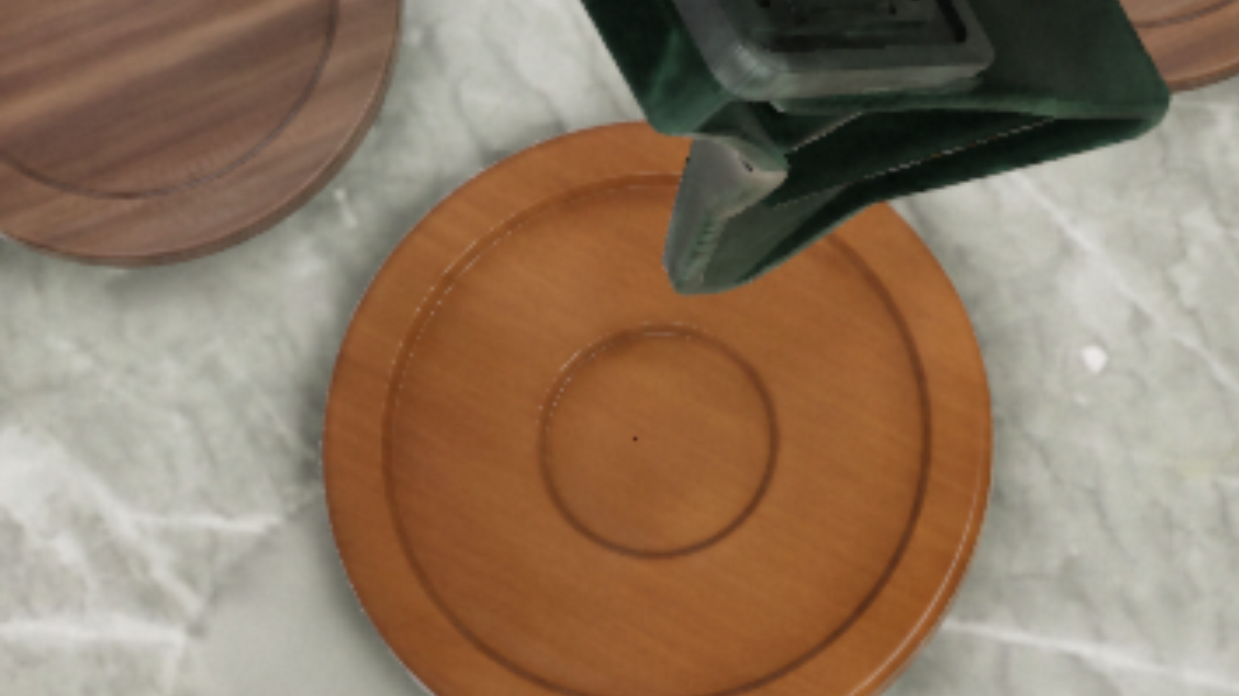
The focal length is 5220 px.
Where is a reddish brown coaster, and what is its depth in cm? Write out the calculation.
Position in the image: (656, 620)
Endpoints: (336, 351), (969, 571)
Size in the image = sqrt((969 - 336)**2 + (571 - 351)**2) = 670 px
True size ~ 11.1 cm
Distance from the camera = focal length * true size / size in the image = 5220 * 11.1 / 670 = 86.5 cm
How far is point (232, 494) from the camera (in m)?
0.87
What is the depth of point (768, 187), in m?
0.65
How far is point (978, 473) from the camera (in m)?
0.86
